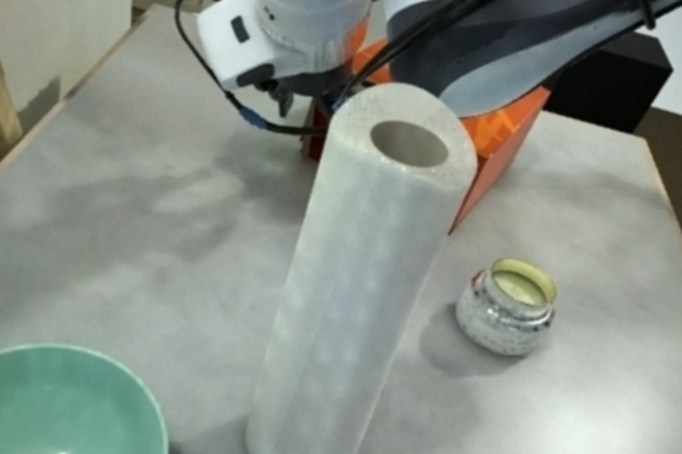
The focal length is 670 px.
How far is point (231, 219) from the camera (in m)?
0.673
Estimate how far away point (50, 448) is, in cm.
45.0
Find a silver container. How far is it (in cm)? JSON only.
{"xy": [504, 301], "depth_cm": 57.7}
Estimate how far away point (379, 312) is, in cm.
35.2
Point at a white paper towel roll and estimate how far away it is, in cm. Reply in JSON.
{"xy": [391, 166], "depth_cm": 29.3}
